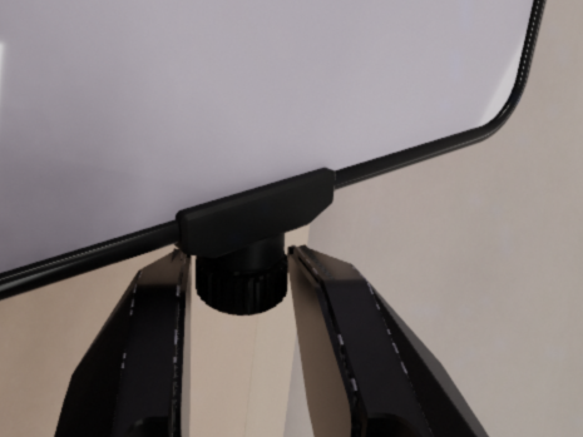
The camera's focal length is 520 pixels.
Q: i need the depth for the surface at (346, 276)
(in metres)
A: Estimated at 0.087 m.
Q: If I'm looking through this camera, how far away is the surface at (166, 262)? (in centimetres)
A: Close to 9.6 cm.
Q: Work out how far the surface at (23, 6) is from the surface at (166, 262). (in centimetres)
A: Looks like 5.4 cm.
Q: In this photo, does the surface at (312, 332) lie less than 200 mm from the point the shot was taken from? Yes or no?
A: Yes.
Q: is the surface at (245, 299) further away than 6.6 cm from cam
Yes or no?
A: Yes.
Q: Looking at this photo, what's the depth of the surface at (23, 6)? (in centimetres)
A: Somewhere near 5.4 cm.
